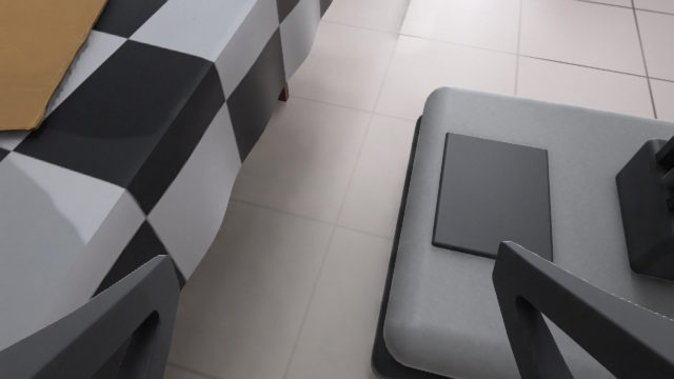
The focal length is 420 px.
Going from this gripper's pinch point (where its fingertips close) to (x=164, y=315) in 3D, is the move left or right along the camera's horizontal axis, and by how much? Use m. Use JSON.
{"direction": "left", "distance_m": 0.044}

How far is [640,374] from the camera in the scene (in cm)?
6.7

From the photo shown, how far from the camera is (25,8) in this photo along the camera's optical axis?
0.393m

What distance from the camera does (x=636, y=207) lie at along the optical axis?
0.531 metres

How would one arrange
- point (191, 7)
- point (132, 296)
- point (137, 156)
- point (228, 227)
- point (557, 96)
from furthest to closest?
1. point (557, 96)
2. point (228, 227)
3. point (191, 7)
4. point (137, 156)
5. point (132, 296)

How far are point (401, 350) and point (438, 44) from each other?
83.4cm

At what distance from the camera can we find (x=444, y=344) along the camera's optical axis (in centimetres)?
47.5

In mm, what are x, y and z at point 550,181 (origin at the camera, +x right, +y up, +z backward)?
(302, 11, -600)

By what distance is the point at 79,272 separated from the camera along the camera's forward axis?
0.258 metres

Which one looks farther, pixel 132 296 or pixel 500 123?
pixel 500 123

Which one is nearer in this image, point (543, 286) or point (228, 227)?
point (543, 286)

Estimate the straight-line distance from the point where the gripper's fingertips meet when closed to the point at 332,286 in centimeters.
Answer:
60.5

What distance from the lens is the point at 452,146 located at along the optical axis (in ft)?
2.057

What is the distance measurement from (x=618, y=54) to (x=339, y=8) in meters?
0.726

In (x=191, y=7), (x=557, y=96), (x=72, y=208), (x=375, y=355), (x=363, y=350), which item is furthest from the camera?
(x=557, y=96)

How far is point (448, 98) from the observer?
69.8 cm

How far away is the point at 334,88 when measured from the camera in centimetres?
98.6

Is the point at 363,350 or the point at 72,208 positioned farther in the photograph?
the point at 363,350

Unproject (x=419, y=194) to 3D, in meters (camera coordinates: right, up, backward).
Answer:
(0.117, -0.007, -0.598)

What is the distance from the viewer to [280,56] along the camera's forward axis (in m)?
0.502

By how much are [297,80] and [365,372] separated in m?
0.661

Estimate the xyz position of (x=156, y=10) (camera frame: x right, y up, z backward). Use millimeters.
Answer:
(-171, 170, -402)

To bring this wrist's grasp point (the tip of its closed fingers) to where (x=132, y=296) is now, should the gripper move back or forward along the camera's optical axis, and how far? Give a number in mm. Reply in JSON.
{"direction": "back", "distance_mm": 27}

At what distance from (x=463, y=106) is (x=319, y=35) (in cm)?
55.6

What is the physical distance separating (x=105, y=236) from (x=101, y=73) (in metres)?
0.154

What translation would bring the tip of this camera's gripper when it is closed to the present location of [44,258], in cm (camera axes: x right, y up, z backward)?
(-17.4, -2.0, -13.4)

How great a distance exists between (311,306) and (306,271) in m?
0.063
